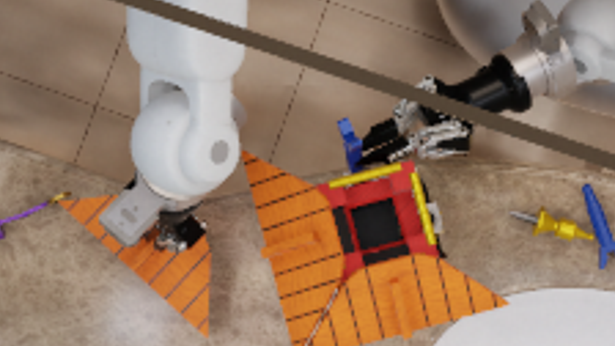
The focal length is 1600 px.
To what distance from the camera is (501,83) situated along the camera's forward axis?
1695mm

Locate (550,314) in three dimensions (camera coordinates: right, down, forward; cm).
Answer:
(28.9, 16.8, 189.2)

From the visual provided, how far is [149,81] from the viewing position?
1470 millimetres

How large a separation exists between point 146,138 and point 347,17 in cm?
128.9

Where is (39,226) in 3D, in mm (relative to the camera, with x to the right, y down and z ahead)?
(-306, 61, 1844)

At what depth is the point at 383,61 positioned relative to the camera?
8.797 ft

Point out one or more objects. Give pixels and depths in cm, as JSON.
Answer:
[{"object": "temple", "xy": [325, 254], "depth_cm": 161.2}]

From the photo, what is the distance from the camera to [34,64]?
2.694m

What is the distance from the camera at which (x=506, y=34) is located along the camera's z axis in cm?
243.7

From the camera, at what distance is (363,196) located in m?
1.649

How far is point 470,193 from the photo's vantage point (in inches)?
72.38

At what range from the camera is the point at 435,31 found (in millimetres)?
2687
